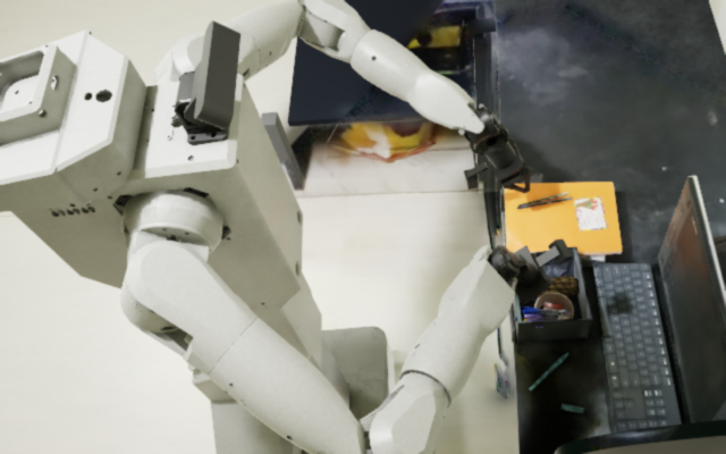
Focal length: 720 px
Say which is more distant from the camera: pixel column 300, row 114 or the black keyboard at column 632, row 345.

Pixel column 300, row 114.

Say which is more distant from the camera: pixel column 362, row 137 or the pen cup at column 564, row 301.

Pixel column 362, row 137.

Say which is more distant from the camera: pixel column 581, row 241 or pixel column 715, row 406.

Pixel column 581, row 241.

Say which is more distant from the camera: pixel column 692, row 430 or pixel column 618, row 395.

Pixel column 618, row 395.

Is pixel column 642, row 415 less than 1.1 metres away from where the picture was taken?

Nope.

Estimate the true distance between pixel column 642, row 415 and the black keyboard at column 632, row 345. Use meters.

0.15 metres.

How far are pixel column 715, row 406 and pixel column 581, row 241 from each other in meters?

0.49 metres.

